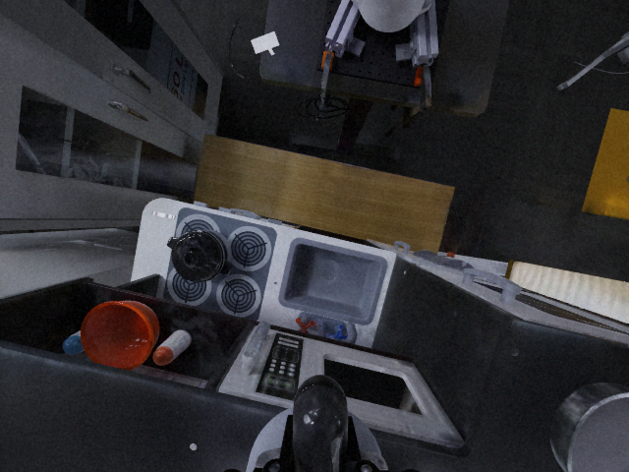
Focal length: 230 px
Who's closer to the camera, the surface at x=3, y=144 or the fridge door at pixel x=507, y=290? Answer in JSON. Answer: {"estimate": "fridge door at pixel x=507, y=290"}
Which is at a greater distance from the camera, the surface at x=133, y=117 or the orange-red bowl at pixel x=124, y=324? Answer in JSON. Answer: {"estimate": "surface at x=133, y=117"}
Which of the black pot lid at pixel x=207, y=253 and the surface at x=274, y=377 is at the greater distance from the camera? Answer in JSON. Answer: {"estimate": "black pot lid at pixel x=207, y=253"}
I'd like to know which is nearer the camera: the microwave door at pixel x=390, y=399 or the white shaker at pixel x=173, y=346. Answer in JSON. Answer: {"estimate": "microwave door"}
Could you check if the surface at x=626, y=422 is closer to the camera than 500 millimetres? Answer in JSON. Answer: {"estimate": true}
